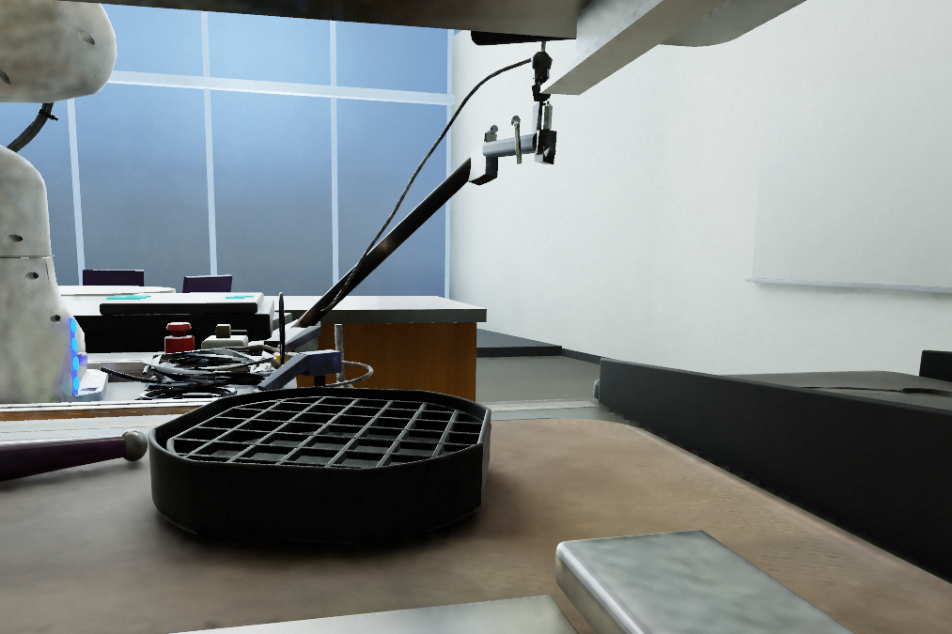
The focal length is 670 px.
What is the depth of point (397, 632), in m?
0.124
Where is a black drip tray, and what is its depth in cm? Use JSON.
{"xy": [458, 477], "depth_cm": 18.6}
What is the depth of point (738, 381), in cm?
25.3
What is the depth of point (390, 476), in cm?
17.3
